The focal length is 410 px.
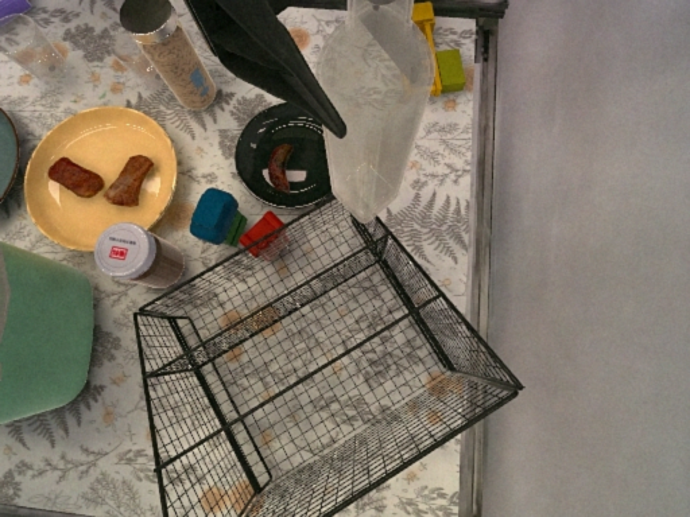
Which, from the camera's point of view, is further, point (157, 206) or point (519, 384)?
point (157, 206)

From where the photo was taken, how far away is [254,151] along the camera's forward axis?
0.56m

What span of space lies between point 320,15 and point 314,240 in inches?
13.49

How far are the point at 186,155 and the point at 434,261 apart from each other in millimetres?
366

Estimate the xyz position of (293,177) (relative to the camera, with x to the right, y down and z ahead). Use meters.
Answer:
(-0.069, -0.109, 0.547)

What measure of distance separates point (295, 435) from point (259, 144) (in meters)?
0.38

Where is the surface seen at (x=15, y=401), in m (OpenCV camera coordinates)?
(-0.316, 0.138, 0.394)

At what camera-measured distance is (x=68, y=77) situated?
0.60 metres

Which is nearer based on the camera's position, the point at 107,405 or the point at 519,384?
the point at 519,384

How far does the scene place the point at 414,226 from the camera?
53.4 cm

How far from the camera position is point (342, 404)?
1.612 ft

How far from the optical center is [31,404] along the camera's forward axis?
1.383 feet

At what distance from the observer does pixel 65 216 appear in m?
0.55

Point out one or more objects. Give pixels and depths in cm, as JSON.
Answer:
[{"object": "yellow plate", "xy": [90, 138], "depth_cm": 56.8}, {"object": "translucent bottle", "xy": [376, 81], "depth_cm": 17.5}, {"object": "clear cup", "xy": [27, 38], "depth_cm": 57.1}, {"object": "black wire basket", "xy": [497, 383], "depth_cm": 30.9}, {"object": "brown jar", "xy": [162, 276], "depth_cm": 48.8}]

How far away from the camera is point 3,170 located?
21.92 inches

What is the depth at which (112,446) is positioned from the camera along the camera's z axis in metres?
0.49

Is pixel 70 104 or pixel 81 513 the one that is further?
pixel 70 104

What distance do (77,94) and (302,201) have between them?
0.37 m
